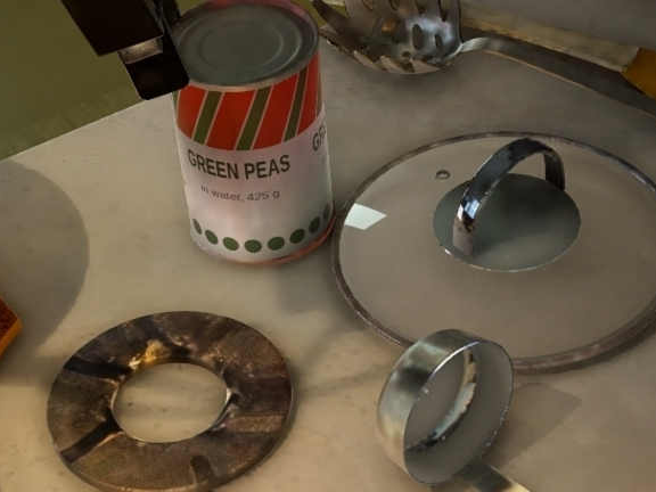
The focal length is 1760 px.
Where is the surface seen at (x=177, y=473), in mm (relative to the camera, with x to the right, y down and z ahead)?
(-66, 100, 773)

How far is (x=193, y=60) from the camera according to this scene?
82.6 centimetres

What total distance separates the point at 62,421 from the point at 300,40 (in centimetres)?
20.9

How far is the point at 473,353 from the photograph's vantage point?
774 millimetres

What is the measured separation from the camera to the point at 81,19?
2.121ft

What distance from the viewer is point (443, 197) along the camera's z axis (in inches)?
34.44

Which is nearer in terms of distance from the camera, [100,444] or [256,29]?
[100,444]

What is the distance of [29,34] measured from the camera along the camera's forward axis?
2624mm

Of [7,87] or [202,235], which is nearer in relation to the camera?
[202,235]

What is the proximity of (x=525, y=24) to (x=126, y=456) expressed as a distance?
0.359 metres

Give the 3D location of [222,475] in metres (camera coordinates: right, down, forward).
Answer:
(-0.046, 0.100, 0.770)

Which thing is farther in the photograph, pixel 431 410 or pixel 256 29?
pixel 256 29

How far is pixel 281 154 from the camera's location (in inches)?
32.87

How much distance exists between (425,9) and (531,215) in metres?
0.185

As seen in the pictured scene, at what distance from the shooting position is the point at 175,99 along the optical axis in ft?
2.725

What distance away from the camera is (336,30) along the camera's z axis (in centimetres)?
100.3

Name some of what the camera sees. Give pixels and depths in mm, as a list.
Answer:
- metal utensil [442, 374]: 769 mm
- spaghetti server [450, 30]: 982 mm
- glass lid [483, 261]: 838 mm

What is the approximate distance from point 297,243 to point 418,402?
141 millimetres
